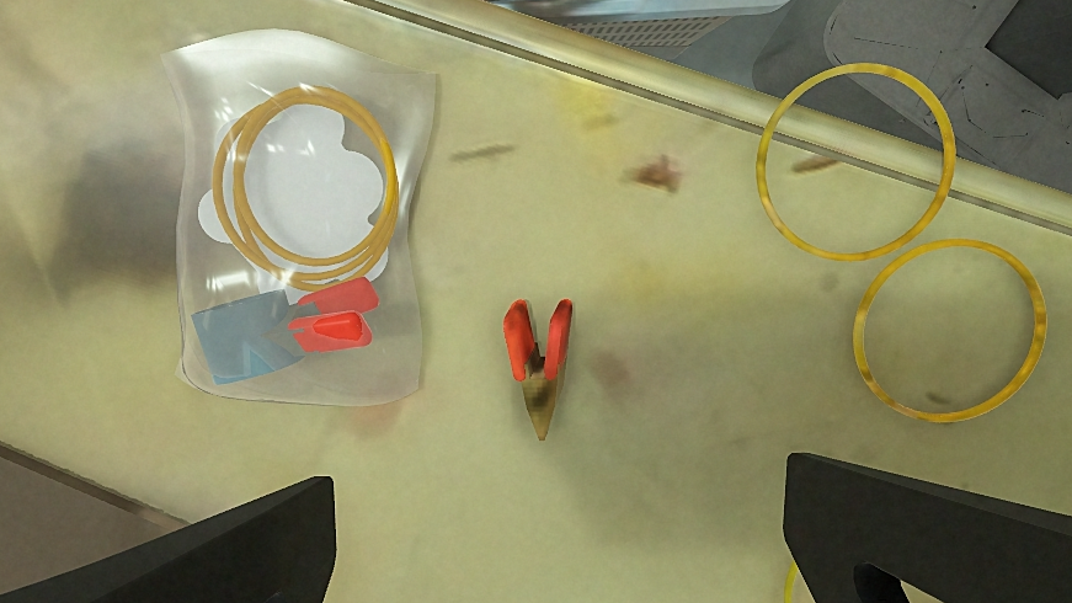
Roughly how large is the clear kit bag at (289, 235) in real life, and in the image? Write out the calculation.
True size ≈ 8.8 cm
Endpoints: (280, 403), (300, 31)
Size in the image = √((300 - 280)² + (403 - 31)²) = 373 px
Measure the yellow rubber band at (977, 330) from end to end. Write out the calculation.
True size ≈ 4.8 cm
Endpoints: (852, 330), (1046, 330)
Size in the image = 1046 - 852 = 194 px
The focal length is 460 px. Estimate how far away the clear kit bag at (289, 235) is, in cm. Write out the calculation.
Distance from the camera = focal length × true size / size in the image = 460 × 8.8 / 373 = 10.9 cm
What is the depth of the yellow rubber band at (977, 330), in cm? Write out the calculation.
Distance from the camera = focal length × true size / size in the image = 460 × 4.8 / 194 = 11.4 cm
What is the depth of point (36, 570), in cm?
12.1
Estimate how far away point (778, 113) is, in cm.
10.8
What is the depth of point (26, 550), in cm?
12.1
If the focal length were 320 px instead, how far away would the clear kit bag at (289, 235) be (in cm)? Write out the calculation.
Distance from the camera = focal length × true size / size in the image = 320 × 8.8 / 373 = 7.5 cm
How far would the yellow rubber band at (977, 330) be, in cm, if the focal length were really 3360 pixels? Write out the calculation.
Distance from the camera = focal length × true size / size in the image = 3360 × 4.8 / 194 = 83.1 cm
